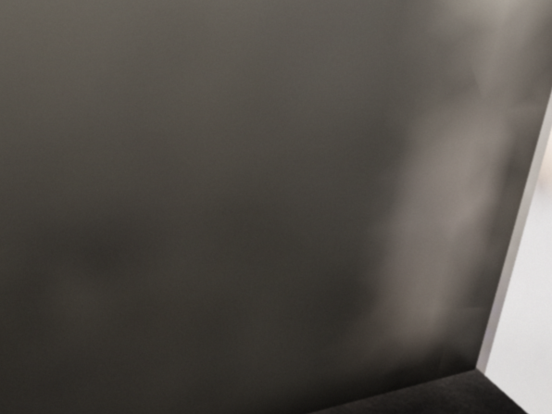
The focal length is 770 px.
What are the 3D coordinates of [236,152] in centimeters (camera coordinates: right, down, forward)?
(-11.6, -16.2, 228.3)

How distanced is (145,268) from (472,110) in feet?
3.990

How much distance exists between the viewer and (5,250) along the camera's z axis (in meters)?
2.072

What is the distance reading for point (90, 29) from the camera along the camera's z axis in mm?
1906

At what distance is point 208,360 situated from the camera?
8.573 feet

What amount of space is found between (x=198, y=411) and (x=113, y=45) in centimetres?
135.7

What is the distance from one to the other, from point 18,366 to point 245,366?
0.795 metres

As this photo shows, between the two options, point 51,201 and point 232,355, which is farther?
point 232,355

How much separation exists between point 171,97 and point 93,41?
278mm

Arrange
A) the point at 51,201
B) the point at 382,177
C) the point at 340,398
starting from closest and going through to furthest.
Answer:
1. the point at 51,201
2. the point at 382,177
3. the point at 340,398

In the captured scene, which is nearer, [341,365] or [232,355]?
[232,355]

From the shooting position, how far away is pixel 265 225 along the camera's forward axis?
8.075 feet

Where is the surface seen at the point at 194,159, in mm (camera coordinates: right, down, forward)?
(-237, -137, 2225)

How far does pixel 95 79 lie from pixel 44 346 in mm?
837

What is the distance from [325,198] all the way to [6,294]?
103.4 cm

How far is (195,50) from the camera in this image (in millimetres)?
2071

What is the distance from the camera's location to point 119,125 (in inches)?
81.31

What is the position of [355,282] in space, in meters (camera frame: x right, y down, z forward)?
(0.277, 0.267, 2.770)

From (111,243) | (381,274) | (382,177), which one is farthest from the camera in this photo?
(381,274)

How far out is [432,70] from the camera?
2.491 metres

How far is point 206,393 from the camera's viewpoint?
267.6 cm

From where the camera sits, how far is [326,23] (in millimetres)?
2226

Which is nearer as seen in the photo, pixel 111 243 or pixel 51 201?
pixel 51 201
